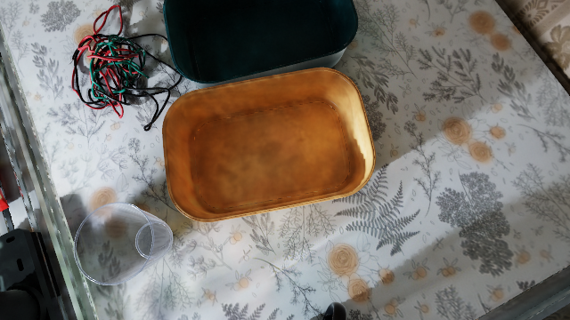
> How far is the orange plastic box at <289, 146> from where the picture was taken (m)? Answer in a sentence.
Relative to the camera, the orange plastic box at <289, 146> sits at a depth of 0.429 metres.
> What is the distance between the camera and the clear plastic container at <121, 235> (m)? Answer in a sentence.
In this image, the depth of the clear plastic container at <121, 235> is roughly 0.383 metres.
> Tell me the distance from the viewpoint to the point at <550, 256>. Report lengths in m. Answer in a sentence.
By my estimate, the point at <550, 256> is 0.392 metres from the camera.
> Quick one: depth of the black cable at <74, 58> (m)? Answer in a sentence.
The depth of the black cable at <74, 58> is 0.429 metres.
> Give an estimate of the distance between the black cable at <74, 58> and the orange plastic box at <289, 146>. Report lengths in m. Reply in plain English.
Straight-line distance, the black cable at <74, 58> to the orange plastic box at <289, 146>: 0.322 metres.
> If I'm looking through this camera, how far away is the point at <453, 242> (m)? Answer in a sentence.
Along the camera's viewing axis, the point at <453, 242> is 0.398 metres out.
> The point at <346, 268> is less than 0.2 metres from camera, true? Return a boolean.
false
> What depth would a depth sensor at the camera report for the point at <133, 86> (m)? Answer in a sentence.
The point at <133, 86> sits 0.449 metres from the camera.
